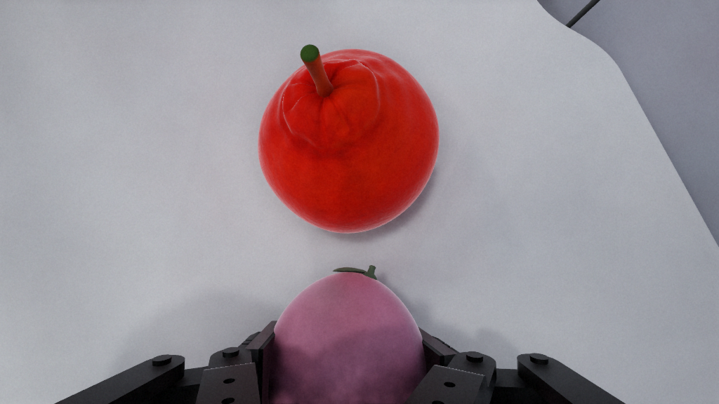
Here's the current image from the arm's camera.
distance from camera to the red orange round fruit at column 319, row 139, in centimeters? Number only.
10.5
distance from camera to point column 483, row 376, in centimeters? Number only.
7.3
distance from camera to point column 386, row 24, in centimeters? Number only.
18.9
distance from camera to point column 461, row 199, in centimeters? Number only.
18.0
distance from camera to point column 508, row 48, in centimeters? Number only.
18.8
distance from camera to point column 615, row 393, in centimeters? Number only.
17.2
